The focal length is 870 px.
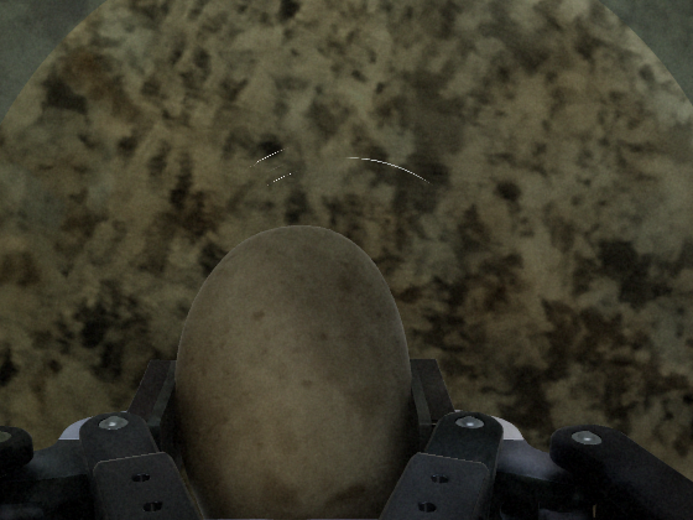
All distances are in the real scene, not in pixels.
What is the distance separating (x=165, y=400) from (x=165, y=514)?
0.191ft

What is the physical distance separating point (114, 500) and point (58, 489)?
0.033 metres

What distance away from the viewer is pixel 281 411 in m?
0.165

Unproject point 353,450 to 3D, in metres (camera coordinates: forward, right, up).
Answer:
(0.167, 0.001, -0.036)

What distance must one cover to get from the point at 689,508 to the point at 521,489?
0.098 feet

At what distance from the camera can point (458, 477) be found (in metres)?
0.129

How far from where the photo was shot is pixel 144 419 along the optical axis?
0.163 metres

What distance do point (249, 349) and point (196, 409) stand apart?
0.016 meters

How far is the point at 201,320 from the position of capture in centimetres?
17.8

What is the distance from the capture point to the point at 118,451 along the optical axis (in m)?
0.143

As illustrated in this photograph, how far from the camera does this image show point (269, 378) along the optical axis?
0.547ft

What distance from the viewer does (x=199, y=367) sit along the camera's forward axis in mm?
173

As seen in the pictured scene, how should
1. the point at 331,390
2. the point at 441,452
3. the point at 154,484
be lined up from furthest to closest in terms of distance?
the point at 331,390, the point at 441,452, the point at 154,484

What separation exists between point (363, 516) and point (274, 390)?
31 millimetres

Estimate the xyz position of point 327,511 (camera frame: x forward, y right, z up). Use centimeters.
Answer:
(16.6, -0.4, -4.8)

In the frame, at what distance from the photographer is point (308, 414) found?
0.165 m

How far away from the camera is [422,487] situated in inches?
4.94

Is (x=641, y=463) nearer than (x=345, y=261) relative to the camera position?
Yes

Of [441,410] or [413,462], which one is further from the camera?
[441,410]

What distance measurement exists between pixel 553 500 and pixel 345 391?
4.3 cm

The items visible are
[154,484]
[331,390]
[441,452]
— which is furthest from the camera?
[331,390]

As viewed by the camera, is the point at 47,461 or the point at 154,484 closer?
the point at 154,484

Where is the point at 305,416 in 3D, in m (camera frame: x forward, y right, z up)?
(0.165, -0.008, -0.030)
